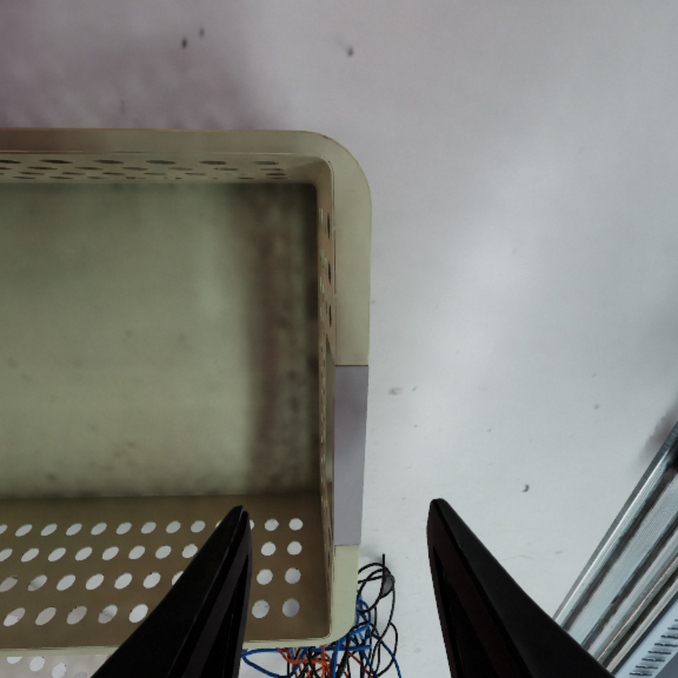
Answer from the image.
- How far back from the lens is the green basket at (185, 393)? Tell me briefly.
- Estimated at 0.209 m.
- Relative to the hand, does the green basket at (185, 393) fall on the left or right? Tell me briefly.
- Easy: left.
- Is point (556, 299) positioned less than 0.29 m from the arm's fingertips?
- yes
- How far am I from point (17, 456), measured at the fingertips? Tell me briefly.
- Looks like 0.233 m.
- To aim at point (241, 11), where should the TCP go, across and up or down? Tell me briefly.
- Move 0.037 m left and 0.141 m up.
- How far forward is point (241, 11), measured from the fingertips along where the gripper points? Tell me briefly.
- Estimated 0.127 m.
